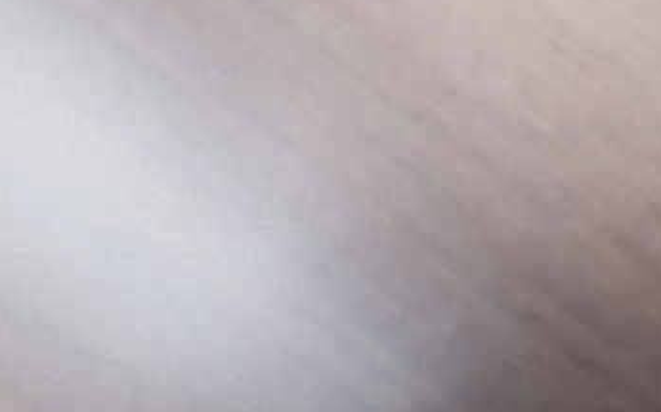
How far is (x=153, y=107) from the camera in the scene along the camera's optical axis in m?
0.105

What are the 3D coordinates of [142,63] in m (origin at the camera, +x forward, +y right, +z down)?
(0.106, -0.024, -0.018)

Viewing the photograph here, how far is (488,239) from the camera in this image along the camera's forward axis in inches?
3.86

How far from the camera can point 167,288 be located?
0.340 ft

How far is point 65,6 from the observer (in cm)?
10.8

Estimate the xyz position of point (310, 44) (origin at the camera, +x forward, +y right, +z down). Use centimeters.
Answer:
(10.3, -0.2, -2.1)

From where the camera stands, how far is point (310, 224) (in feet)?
0.333

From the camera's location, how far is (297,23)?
0.103 m

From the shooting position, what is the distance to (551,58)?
9.8 centimetres

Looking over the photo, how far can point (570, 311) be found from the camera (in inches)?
3.78

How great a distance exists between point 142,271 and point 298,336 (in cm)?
2.2

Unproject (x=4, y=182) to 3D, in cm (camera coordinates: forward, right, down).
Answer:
(10.7, -4.2, -0.3)

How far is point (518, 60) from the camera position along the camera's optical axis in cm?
9.9
